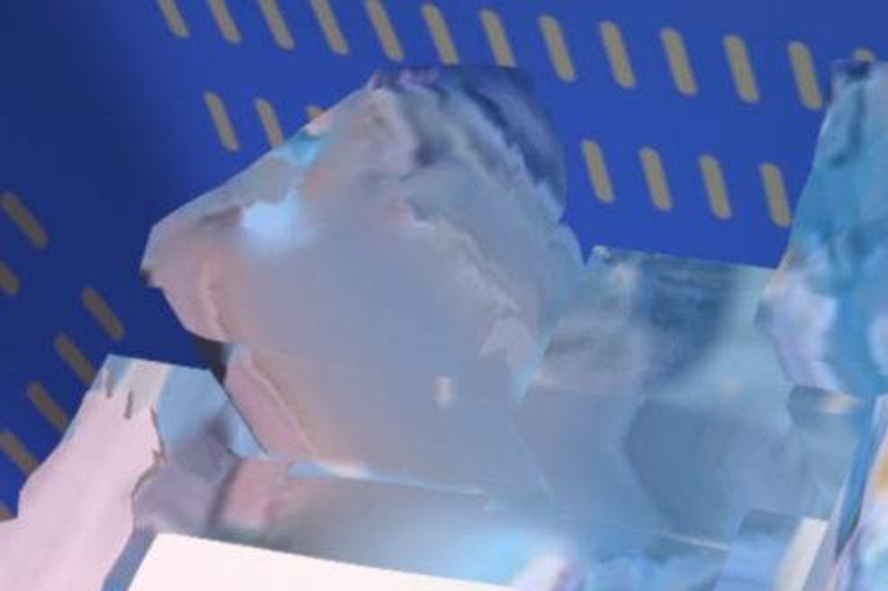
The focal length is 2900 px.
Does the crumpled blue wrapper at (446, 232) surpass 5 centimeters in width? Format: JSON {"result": true}
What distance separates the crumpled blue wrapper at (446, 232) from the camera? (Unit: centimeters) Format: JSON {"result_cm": 97.8}
